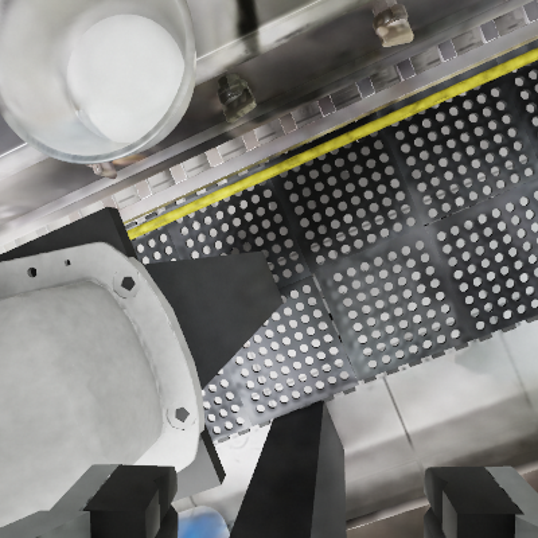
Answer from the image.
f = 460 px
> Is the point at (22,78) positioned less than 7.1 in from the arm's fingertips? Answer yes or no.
no
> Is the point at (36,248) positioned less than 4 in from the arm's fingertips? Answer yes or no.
no
